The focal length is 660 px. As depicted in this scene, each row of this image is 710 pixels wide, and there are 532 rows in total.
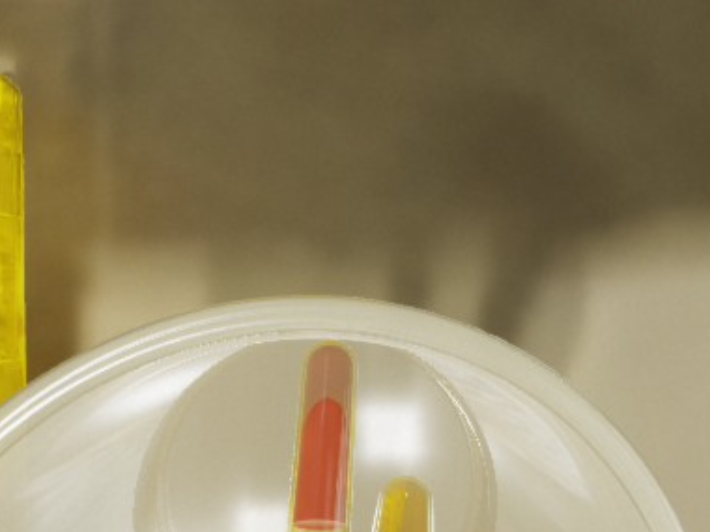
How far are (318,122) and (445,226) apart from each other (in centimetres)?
3.8

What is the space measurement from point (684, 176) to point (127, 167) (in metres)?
0.13

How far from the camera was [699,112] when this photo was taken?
0.526 ft

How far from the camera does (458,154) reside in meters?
0.16

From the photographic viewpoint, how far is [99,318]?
0.15 metres

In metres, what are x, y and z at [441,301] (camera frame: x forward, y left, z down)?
(0.156, -0.022, 0.009)

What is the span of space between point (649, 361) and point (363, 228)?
7.9 cm

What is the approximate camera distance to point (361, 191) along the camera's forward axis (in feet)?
0.52

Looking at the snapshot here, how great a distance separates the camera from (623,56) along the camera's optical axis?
0.526 ft

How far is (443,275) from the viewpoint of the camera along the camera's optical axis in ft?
0.51

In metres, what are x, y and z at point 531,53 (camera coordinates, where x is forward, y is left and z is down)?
(0.160, -0.044, -0.052)

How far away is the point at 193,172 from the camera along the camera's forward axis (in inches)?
6.15

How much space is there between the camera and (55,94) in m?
0.16

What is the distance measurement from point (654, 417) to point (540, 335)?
1.43 inches

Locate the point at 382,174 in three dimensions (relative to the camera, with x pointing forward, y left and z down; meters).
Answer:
(0.157, -0.007, -0.022)

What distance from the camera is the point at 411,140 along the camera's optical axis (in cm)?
15.8

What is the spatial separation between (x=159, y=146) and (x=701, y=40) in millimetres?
135
